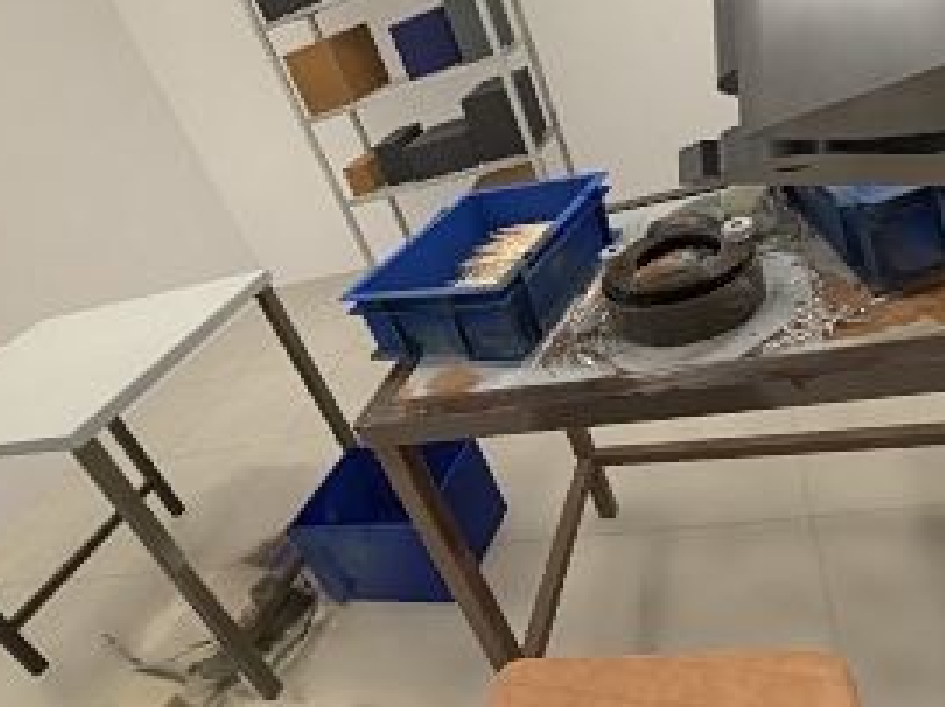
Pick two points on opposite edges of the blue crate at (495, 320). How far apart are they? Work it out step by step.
Actual span ~ 45.5 cm
Opposite edges: (394, 360), (605, 185)
Apparent span = sqrt((605 - 394)**2 + (360 - 185)**2) = 274 px
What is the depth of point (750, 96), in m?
0.053
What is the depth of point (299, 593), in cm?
180.6
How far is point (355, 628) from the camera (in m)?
1.729
